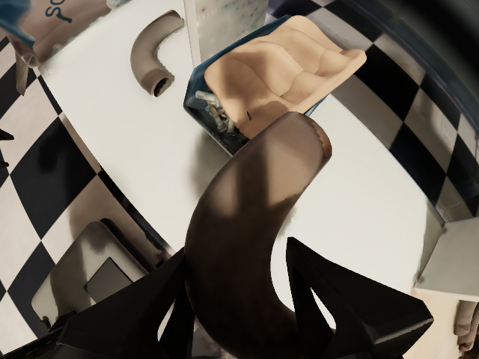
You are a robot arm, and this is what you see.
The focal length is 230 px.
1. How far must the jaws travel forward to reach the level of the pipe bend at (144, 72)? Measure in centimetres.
19.1 cm.
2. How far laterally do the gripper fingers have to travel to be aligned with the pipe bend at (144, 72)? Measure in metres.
0.110 m left.
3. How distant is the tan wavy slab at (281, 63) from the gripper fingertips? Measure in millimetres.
176 mm.
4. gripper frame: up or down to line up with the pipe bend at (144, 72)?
Up.
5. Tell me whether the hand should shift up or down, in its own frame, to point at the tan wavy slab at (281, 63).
Up.
